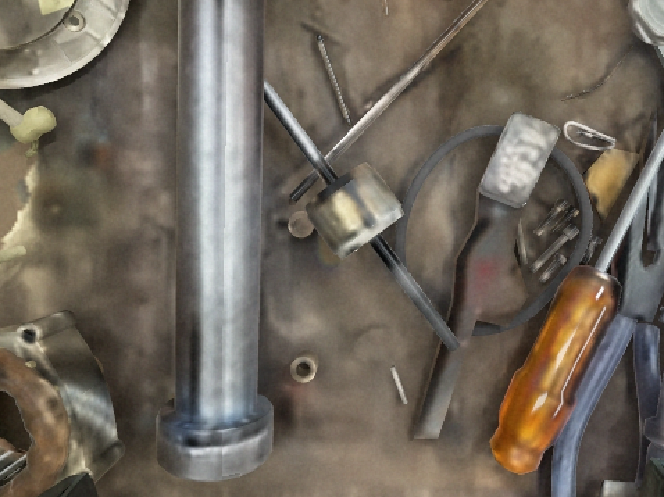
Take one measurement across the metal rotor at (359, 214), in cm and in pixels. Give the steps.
True span ~ 3.7 cm
Endpoints: (323, 240), (391, 191)
Span in the image = sqrt((391 - 323)**2 + (240 - 191)**2) = 84 px
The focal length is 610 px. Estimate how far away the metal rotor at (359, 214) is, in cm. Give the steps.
Distance = focal length * true span / span in the image = 610 * 3.7 / 84 = 26.9 cm
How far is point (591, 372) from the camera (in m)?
0.294
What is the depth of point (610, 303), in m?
0.275
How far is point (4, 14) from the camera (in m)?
0.273
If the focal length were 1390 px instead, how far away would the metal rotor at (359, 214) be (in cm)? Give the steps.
Distance = focal length * true span / span in the image = 1390 * 3.7 / 84 = 61.2 cm
